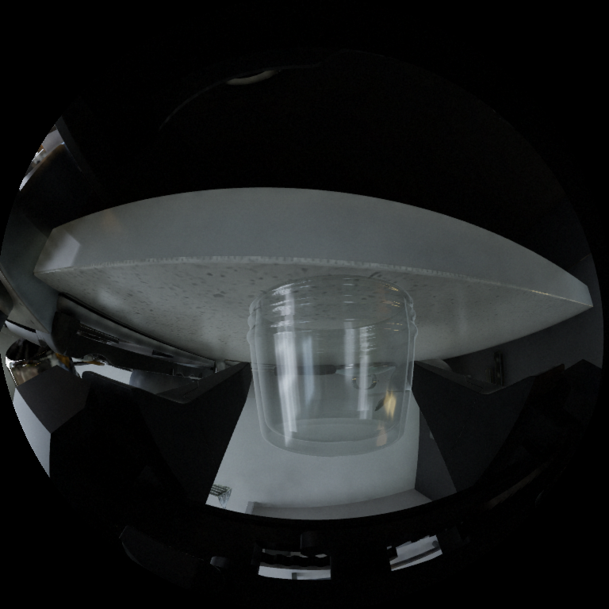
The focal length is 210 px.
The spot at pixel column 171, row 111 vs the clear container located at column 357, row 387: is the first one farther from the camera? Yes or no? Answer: no
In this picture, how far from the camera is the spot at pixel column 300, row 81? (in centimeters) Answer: About 11.0 cm from the camera.
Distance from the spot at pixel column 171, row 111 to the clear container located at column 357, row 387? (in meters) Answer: Looks like 0.072 m.
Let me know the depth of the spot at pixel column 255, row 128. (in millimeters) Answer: That's 156 mm.
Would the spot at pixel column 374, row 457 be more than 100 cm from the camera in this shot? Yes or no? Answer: no
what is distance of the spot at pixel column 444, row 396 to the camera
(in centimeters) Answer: Around 6.9 cm.
